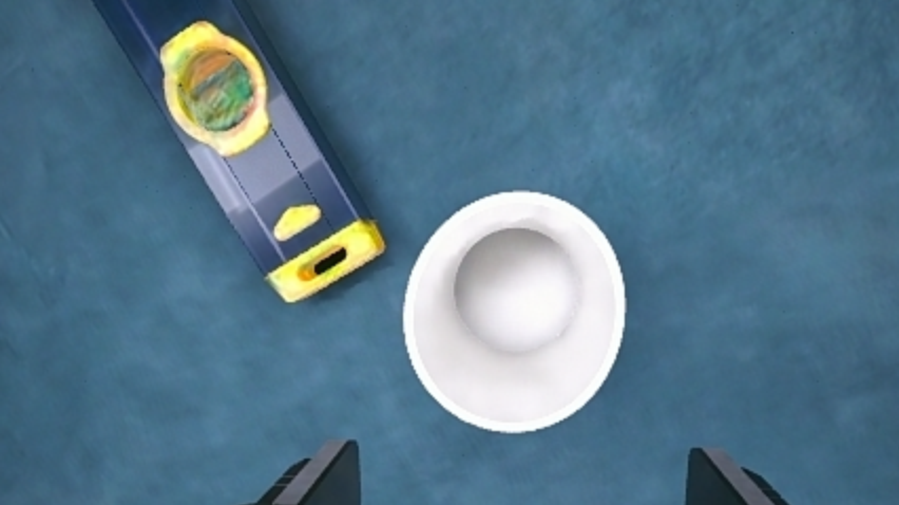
point (x=197, y=22) horizontal side vs hand: left
side offset from the jaws to the white paper cup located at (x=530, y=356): 0.5 cm right
TCP to the white paper cup along tool axis: 9.3 cm
the white paper cup vertical offset from gripper line, tool frame: 1.0 cm up
point (x=197, y=22) height off gripper centerline, wrist view: 14.1 cm up
